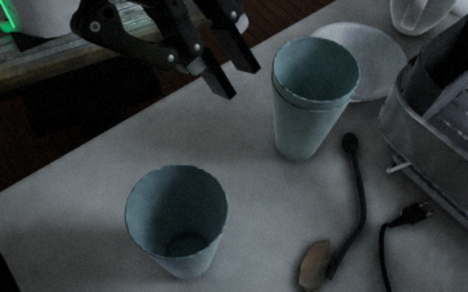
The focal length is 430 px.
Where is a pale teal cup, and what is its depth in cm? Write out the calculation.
Location: (316, 70)
Opposite edges: (272, 73), (359, 73)
Apparent span = 359 - 272 = 87 px
Real span ≈ 8.9 cm
Depth = focal length · real span / apparent span = 430 · 8.9 / 87 = 44.0 cm
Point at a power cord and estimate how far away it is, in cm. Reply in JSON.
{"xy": [407, 214], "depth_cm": 49.2}
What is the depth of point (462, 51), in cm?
48.5
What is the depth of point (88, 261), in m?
0.470
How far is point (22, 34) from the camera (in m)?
0.757
